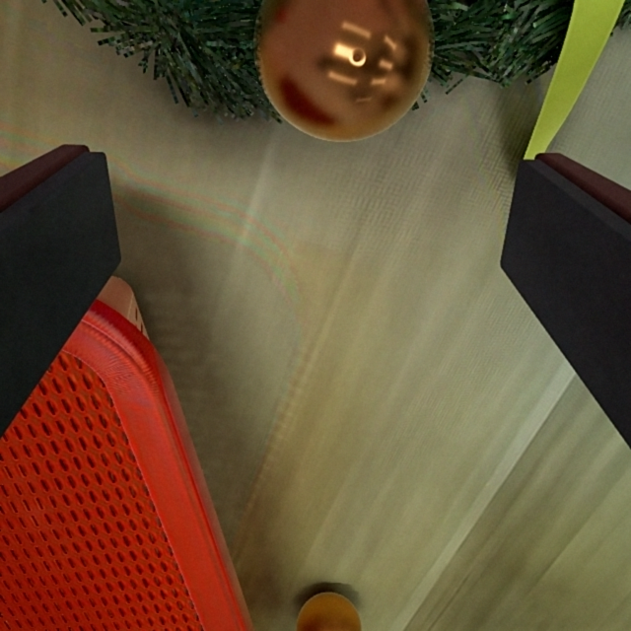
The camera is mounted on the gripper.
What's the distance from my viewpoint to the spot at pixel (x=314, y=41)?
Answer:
5.5 in
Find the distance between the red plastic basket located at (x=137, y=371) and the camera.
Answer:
6.1 in
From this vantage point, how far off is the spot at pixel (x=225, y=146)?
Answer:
9.3 in
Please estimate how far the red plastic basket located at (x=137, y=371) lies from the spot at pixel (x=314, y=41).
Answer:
3.7 in
